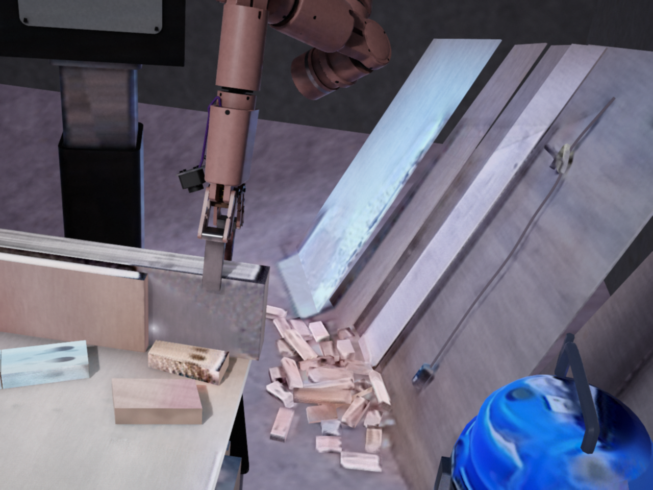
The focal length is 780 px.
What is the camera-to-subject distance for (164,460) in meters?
0.766

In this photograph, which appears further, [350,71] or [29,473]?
[350,71]

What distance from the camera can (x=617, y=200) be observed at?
1672 millimetres

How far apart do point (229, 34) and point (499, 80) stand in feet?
5.147

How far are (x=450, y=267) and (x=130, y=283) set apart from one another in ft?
4.724

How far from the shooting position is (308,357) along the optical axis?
229.6 centimetres

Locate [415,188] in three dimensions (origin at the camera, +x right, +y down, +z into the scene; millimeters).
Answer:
(276, -176, 2418)

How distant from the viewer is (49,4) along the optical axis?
47.40 inches

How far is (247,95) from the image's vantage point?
0.825 meters

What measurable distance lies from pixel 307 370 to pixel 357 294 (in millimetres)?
362

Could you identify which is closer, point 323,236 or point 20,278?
point 20,278

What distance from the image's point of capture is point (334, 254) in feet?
8.561

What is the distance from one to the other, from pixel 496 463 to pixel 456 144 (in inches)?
49.05

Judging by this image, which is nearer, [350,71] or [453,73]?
[350,71]

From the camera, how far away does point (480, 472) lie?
1.312 metres

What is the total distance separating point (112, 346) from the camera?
905 millimetres

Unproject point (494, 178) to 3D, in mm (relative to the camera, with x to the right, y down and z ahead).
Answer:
(451, -179, 2087)

